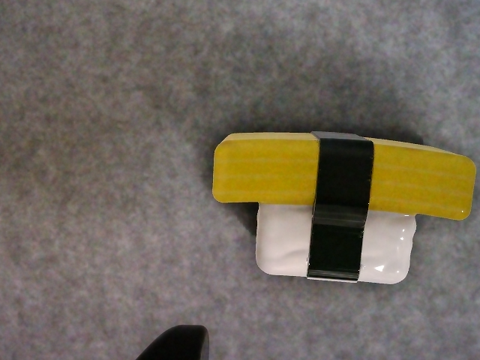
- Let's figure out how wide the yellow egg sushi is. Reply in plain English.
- Around 2.5 cm across.
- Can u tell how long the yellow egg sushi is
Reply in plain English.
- 4.0 cm.
